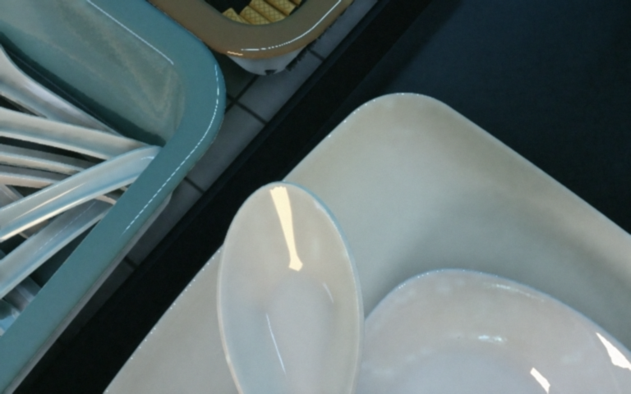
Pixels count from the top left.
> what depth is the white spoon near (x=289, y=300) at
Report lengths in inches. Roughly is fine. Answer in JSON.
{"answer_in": 7}
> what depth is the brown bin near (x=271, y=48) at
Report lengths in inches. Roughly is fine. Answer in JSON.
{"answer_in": 8}
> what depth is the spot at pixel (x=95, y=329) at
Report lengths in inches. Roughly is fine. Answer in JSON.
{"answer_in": 10}
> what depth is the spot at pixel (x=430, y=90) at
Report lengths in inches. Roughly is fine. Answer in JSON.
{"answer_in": 12}
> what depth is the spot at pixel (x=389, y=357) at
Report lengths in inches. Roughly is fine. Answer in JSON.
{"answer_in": 10}
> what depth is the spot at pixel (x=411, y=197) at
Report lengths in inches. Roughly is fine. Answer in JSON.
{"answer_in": 11}
